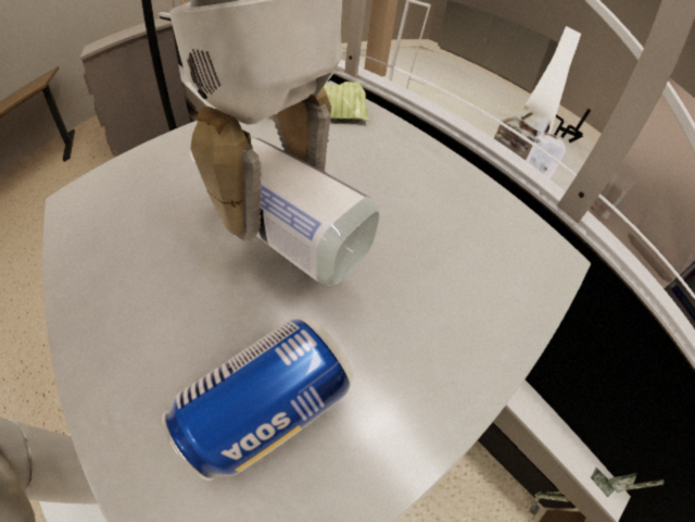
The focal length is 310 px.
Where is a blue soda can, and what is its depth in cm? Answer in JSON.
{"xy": [212, 433], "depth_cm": 14.2}
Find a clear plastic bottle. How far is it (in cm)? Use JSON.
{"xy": [299, 223], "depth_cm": 19.0}
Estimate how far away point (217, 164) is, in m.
0.15
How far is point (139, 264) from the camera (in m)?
0.28
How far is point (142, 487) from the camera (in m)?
0.15
